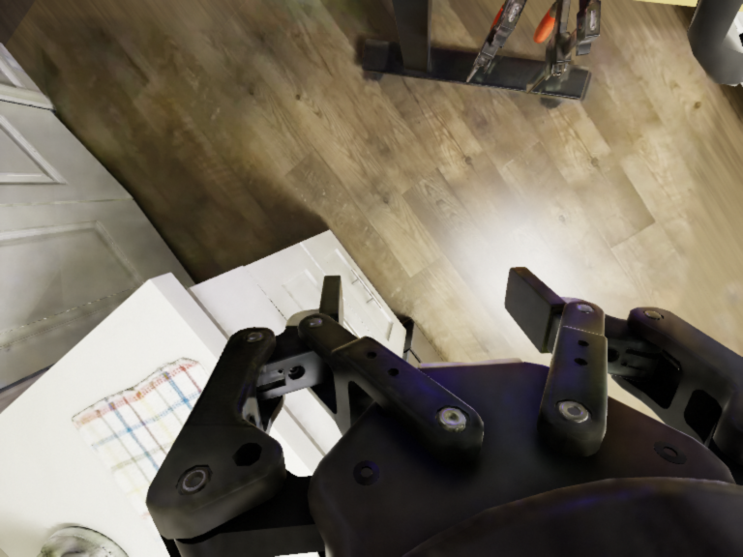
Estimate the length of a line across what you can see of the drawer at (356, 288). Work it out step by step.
Real size ≈ 45.1 cm
Endpoints: (314, 235), (403, 349)
Size in the image = √((403 - 314)² + (349 - 235)²) = 145 px
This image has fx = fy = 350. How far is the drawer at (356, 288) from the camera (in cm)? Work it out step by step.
Distance from the camera = focal length · real size / size in the image = 350 · 45.1 / 145 = 108.9 cm
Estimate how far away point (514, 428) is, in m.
0.076
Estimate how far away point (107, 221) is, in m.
1.230
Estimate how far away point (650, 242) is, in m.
1.151
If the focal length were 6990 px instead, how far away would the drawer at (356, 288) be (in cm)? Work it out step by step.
Distance from the camera = focal length · real size / size in the image = 6990 · 45.1 / 145 = 2174.1 cm
